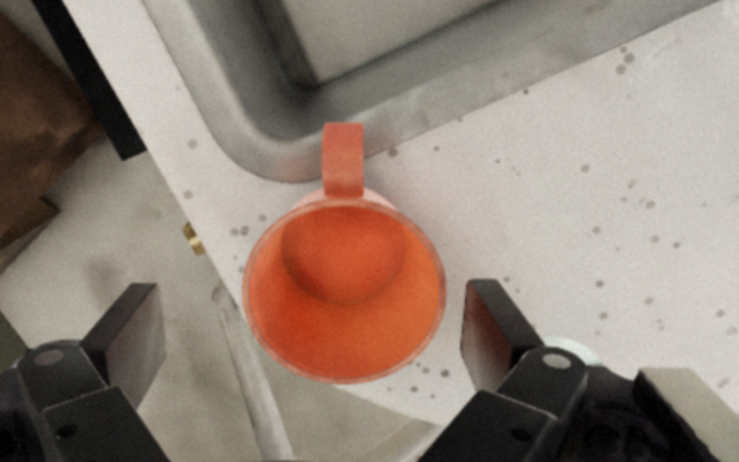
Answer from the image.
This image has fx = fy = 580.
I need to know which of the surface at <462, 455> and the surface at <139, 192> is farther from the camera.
The surface at <139, 192> is the more distant one.
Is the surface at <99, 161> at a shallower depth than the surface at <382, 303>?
No.
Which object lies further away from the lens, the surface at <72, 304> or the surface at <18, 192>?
Probably the surface at <72, 304>.
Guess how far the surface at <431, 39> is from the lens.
About 23.7 cm.
